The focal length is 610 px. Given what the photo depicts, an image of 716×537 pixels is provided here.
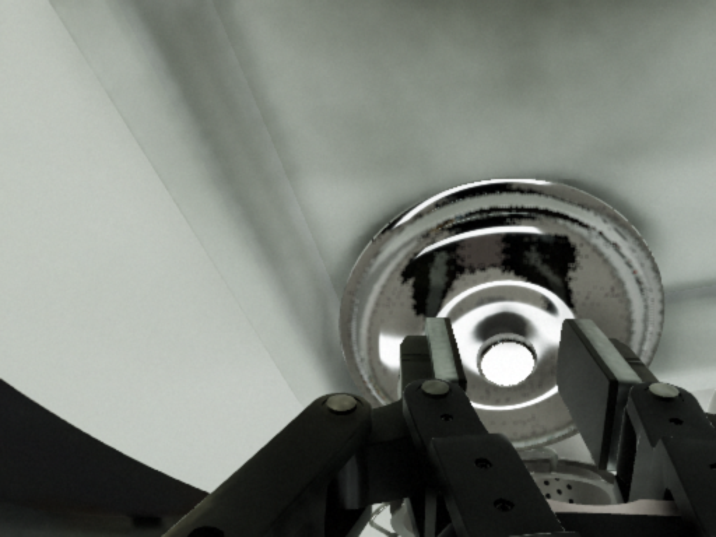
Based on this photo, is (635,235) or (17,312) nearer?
(635,235)

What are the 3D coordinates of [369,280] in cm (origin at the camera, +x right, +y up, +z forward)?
(0.3, -0.3, 17.7)

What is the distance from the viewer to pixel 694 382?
0.193 meters

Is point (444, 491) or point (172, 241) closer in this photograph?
point (444, 491)

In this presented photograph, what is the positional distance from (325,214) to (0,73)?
0.085 meters

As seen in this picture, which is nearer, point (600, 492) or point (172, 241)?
point (172, 241)

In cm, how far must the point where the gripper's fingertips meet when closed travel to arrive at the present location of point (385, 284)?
3.7

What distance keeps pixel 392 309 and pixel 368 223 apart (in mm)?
26

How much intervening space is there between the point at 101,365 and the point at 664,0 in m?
0.220

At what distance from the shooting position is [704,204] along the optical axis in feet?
0.582

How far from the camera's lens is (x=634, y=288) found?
6.73 inches

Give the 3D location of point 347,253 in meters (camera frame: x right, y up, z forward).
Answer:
(-0.003, 0.005, 0.189)

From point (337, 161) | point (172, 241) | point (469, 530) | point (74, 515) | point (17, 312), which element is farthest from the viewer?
point (74, 515)

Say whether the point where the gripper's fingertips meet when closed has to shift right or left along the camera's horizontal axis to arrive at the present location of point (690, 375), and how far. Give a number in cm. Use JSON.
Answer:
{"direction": "right", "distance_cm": 6.5}

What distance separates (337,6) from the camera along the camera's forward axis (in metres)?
0.127

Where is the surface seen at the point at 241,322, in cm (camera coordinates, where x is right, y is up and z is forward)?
(-4.2, -1.9, 22.1)

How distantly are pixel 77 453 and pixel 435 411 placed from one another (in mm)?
828

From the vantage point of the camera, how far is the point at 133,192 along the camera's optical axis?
17.0 centimetres

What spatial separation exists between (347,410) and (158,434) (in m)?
0.205

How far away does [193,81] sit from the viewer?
0.119 metres

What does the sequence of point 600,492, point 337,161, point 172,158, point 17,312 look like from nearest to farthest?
point 172,158
point 337,161
point 17,312
point 600,492

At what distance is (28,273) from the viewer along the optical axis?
0.195 meters

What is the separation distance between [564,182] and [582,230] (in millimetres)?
14

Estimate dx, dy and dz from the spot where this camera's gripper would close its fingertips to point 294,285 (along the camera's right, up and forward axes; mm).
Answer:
(-56, 18, 2)

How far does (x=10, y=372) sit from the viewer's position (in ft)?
0.793

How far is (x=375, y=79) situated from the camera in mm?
141

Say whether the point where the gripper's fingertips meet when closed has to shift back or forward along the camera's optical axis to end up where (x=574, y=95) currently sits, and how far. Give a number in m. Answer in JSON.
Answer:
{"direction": "back", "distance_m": 0.019}
